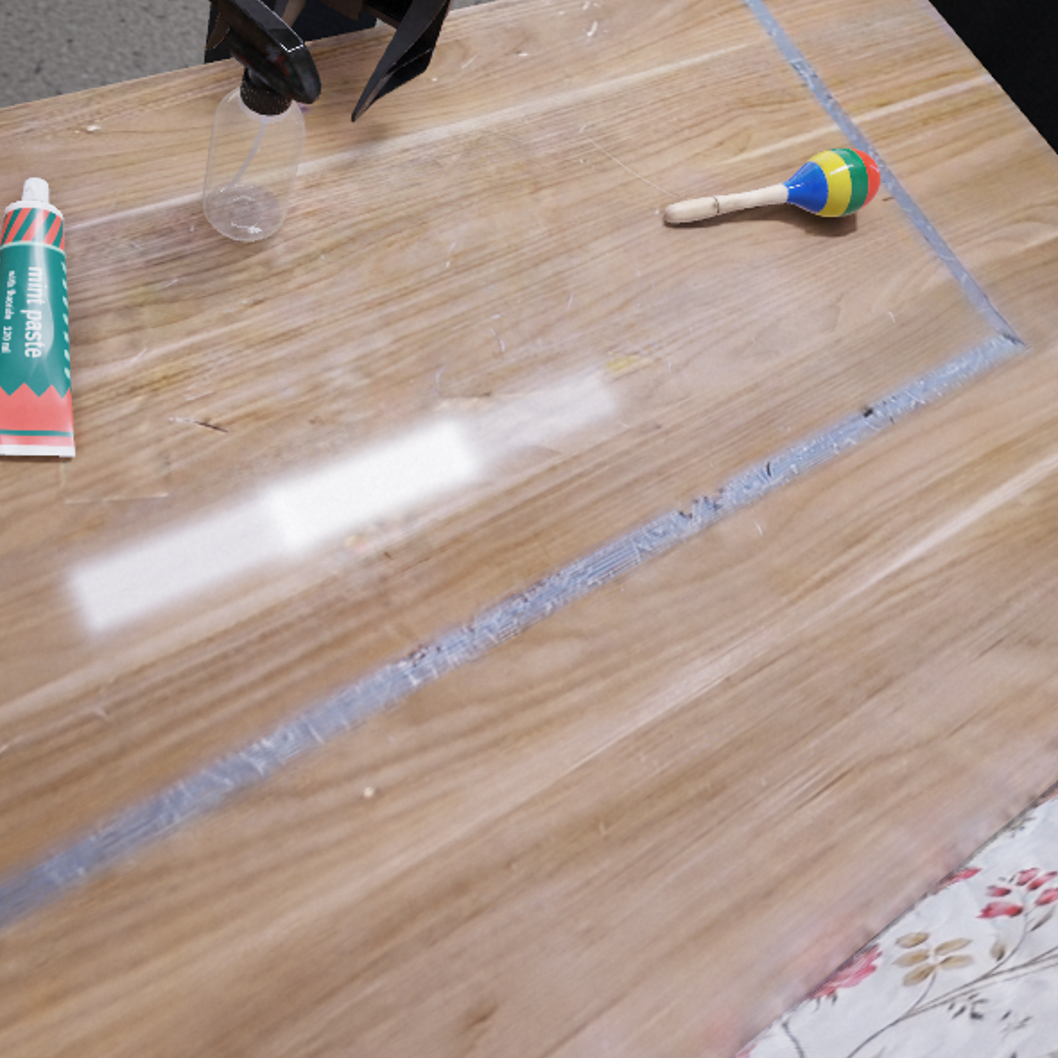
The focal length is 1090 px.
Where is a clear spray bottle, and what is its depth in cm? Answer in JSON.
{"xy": [253, 185], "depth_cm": 70.7}
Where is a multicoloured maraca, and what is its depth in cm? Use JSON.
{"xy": [831, 173], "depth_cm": 89.5}
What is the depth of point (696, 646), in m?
0.719
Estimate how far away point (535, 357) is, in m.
0.791
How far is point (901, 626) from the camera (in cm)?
76.9
